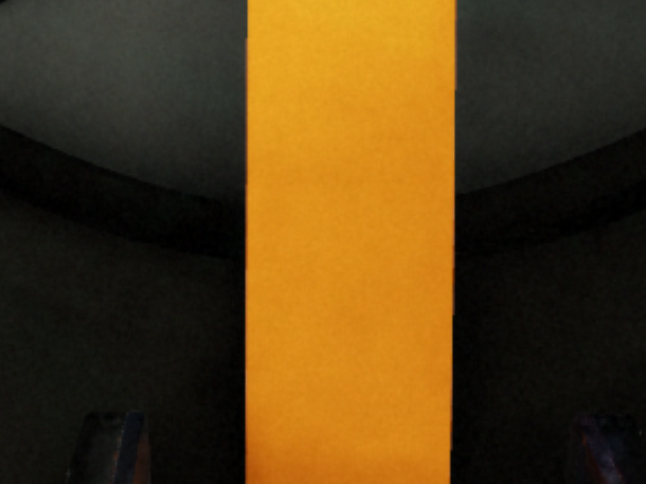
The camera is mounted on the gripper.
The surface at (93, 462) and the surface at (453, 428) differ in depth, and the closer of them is the surface at (93, 462).
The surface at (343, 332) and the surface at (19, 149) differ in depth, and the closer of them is the surface at (343, 332).
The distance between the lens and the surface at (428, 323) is sixteen centimetres.
